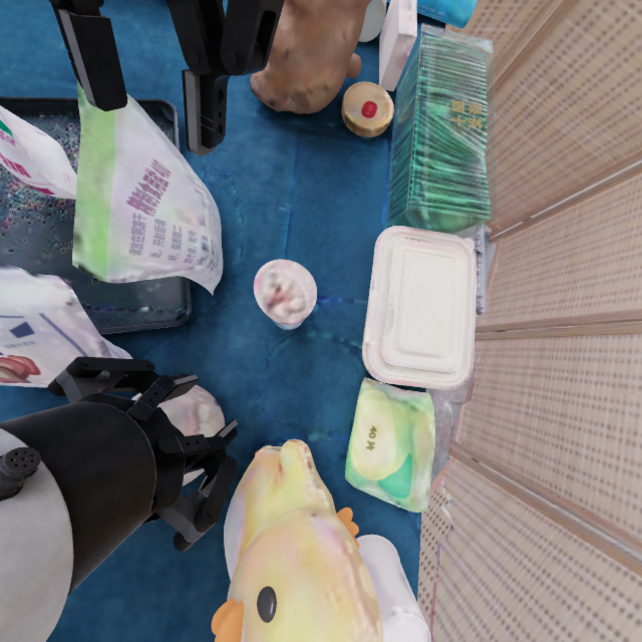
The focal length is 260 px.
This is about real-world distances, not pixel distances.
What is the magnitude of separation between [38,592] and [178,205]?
25.3cm

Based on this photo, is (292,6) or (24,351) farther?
(292,6)

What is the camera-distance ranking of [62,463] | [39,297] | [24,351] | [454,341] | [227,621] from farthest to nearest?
1. [454,341]
2. [24,351]
3. [39,297]
4. [227,621]
5. [62,463]

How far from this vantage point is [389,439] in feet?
0.96

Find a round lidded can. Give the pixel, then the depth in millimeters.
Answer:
(366, 117), 361 millimeters

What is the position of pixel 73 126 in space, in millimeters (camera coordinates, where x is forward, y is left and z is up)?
(318, 304, 239)

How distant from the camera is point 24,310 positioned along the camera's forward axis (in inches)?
6.84

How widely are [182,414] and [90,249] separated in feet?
0.54

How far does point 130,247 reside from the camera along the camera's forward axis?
20.6 cm

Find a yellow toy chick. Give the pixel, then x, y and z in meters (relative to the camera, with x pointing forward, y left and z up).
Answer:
(295, 535), at (0.175, 0.017, -0.145)

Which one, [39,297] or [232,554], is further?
[232,554]

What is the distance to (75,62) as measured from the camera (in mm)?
132

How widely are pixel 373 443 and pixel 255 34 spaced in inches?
12.90

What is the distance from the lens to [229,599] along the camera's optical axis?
169 millimetres

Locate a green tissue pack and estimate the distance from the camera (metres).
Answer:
[394, 413], 0.299 metres

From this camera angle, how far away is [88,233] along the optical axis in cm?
18.6

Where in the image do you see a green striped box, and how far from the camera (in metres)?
(425, 147), 0.300 metres

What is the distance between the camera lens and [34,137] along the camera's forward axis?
0.26 metres

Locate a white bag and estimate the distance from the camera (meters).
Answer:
(114, 233), 0.198 meters

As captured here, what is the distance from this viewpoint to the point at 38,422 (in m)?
0.10

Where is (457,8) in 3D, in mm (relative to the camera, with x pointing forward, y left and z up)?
(387, -205, 468)

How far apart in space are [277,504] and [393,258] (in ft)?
0.87
